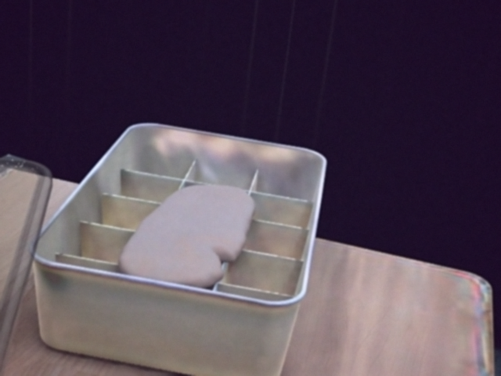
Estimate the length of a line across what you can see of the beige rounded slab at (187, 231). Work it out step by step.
Physical span ≈ 8.7 cm
Opposite edges: (140, 223), (245, 242)
Apparent span = √((245 - 140)² + (242 - 223)²) = 107 px
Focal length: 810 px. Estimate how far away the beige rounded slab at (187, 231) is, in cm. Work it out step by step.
Depth = focal length · physical span / apparent span = 810 · 8.7 / 107 = 65.9 cm
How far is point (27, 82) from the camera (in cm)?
219.8
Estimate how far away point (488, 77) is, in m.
1.658
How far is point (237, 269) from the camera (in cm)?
66.5
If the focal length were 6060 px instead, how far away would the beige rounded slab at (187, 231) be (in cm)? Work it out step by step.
Depth = focal length · physical span / apparent span = 6060 · 8.7 / 107 = 492.7 cm
